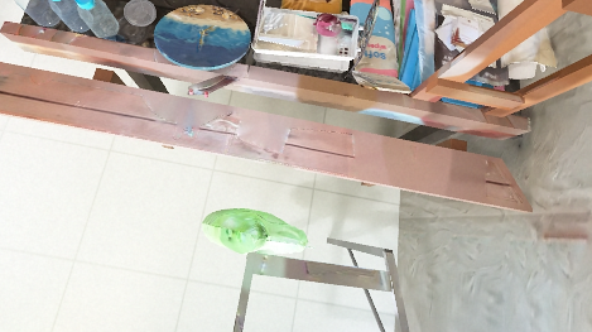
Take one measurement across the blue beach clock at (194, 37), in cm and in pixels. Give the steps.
Real span: about 19.9 cm
Opposite edges: (154, 37), (250, 37)
Span in the image = 250 - 154 = 96 px
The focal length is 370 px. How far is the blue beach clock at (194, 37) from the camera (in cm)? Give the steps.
Distance from the camera = focal length * real span / span in the image = 370 * 19.9 / 96 = 76.7 cm
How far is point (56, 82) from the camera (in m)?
0.766
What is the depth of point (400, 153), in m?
0.803
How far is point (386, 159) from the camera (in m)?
0.796
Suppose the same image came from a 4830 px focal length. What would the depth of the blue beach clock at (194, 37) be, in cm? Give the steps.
Distance from the camera = focal length * real span / span in the image = 4830 * 19.9 / 96 = 1001.2 cm
